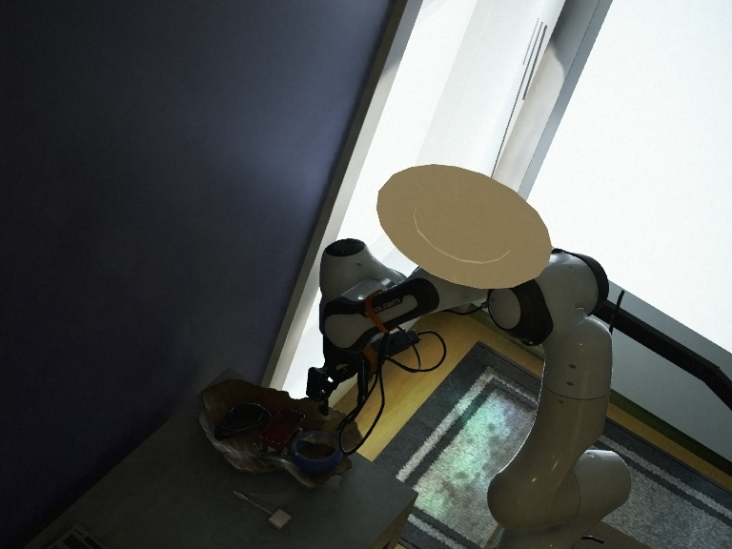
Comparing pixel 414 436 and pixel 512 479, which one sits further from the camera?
pixel 414 436

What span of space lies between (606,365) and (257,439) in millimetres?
863

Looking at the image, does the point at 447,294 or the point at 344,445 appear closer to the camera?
the point at 447,294

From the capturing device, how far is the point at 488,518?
5.101 metres

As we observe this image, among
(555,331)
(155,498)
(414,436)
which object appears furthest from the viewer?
(414,436)

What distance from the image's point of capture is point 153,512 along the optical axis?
3818mm

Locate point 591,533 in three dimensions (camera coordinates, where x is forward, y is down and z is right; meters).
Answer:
(4.018, 0.479, 0.418)

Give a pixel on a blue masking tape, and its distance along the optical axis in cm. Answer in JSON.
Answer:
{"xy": [325, 439], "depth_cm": 400.2}

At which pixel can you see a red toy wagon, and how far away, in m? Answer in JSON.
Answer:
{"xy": [276, 439], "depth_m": 3.977}

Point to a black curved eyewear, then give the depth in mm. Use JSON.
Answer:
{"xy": [259, 412], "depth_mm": 4027}

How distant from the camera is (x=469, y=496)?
5137mm

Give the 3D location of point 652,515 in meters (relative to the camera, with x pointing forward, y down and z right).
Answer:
(5.263, 0.584, 0.695)

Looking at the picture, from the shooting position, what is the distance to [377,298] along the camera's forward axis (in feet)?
11.783

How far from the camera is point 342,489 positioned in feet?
13.079

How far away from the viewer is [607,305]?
4006 mm

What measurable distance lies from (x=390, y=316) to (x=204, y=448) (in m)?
0.561

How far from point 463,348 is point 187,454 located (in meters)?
1.697

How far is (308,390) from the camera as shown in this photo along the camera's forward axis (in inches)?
152.17

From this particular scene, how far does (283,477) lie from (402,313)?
0.543m

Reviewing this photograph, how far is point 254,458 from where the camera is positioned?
3937mm
